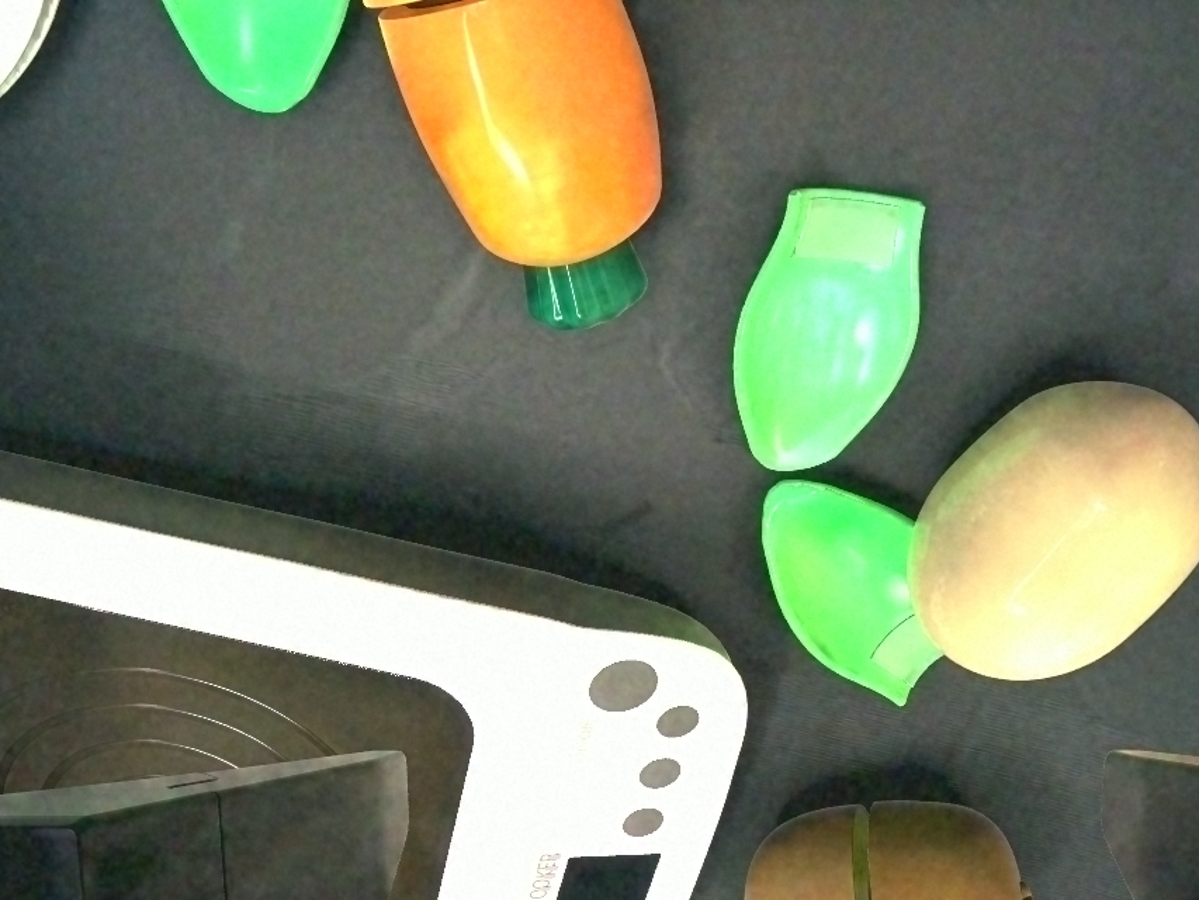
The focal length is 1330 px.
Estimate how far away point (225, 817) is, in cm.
11.1
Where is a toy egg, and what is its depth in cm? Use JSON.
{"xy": [1040, 525], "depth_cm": 22.1}
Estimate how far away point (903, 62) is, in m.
0.22
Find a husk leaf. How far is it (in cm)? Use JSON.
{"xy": [800, 343], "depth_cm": 24.5}
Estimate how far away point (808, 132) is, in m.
0.23
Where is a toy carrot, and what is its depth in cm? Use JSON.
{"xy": [541, 99], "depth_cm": 19.1}
